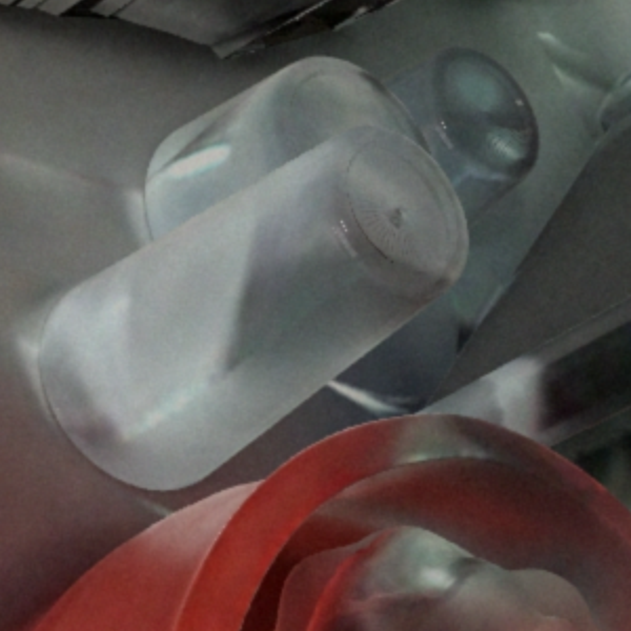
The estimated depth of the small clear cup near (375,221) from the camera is 339 mm.
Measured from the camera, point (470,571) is 324 mm away.
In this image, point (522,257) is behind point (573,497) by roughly 145 mm.
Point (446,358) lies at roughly 470 mm from the camera.
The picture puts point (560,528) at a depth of 370 mm.
